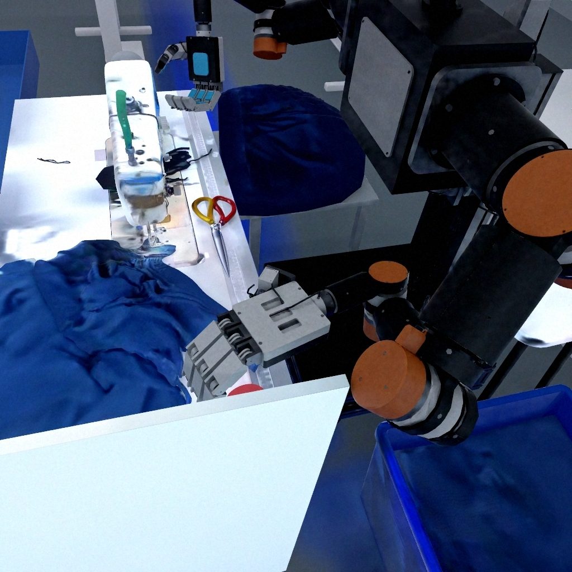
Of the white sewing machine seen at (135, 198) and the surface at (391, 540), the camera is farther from the surface at (391, 540).
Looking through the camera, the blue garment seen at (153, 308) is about 948 mm away.
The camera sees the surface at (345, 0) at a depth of 1084 mm.
